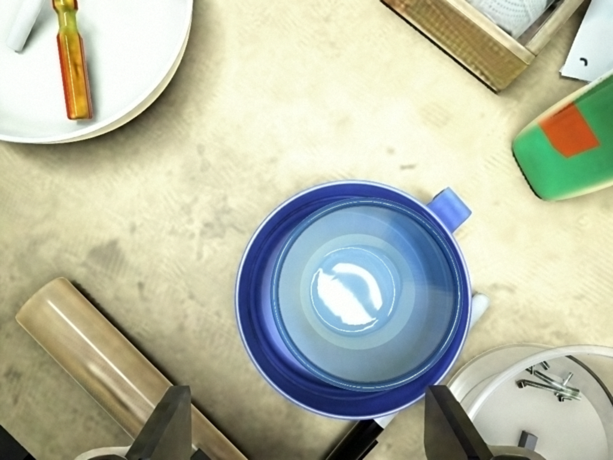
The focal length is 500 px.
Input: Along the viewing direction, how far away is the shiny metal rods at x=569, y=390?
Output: approx. 25.8 centimeters
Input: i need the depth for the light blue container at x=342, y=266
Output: approx. 26.4 centimeters
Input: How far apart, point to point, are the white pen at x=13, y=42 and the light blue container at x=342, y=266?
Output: approx. 21.3 centimeters
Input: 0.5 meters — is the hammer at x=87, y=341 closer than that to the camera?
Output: yes
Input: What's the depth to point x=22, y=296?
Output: approx. 26.8 centimeters
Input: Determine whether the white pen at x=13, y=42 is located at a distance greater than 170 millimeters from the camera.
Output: yes
